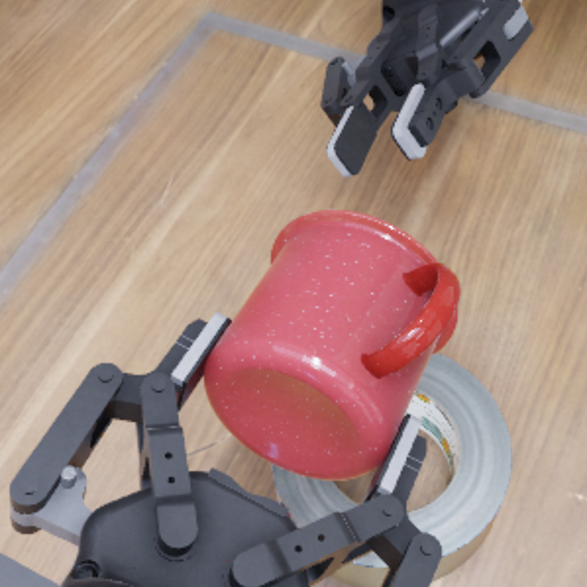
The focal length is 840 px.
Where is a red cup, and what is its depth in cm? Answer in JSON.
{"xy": [301, 381], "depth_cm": 30.6}
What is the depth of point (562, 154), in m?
0.692
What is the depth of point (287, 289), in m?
0.327
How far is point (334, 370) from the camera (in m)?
0.302
